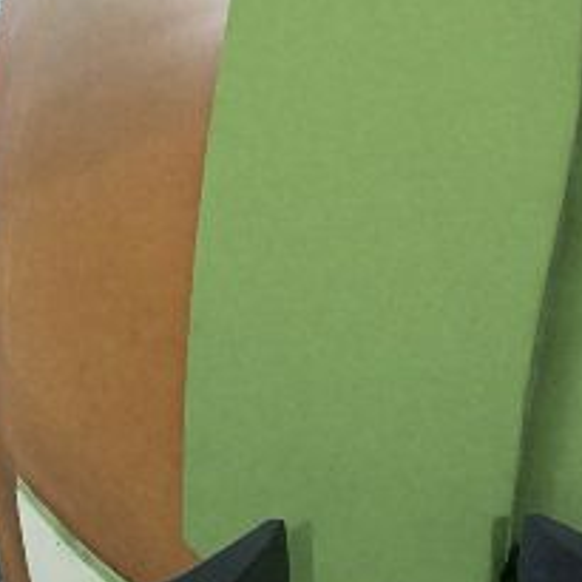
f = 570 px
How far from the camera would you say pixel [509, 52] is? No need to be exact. ~10 cm
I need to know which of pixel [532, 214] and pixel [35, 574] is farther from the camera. pixel [35, 574]
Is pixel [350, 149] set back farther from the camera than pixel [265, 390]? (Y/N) N
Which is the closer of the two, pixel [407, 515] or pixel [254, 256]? pixel [407, 515]
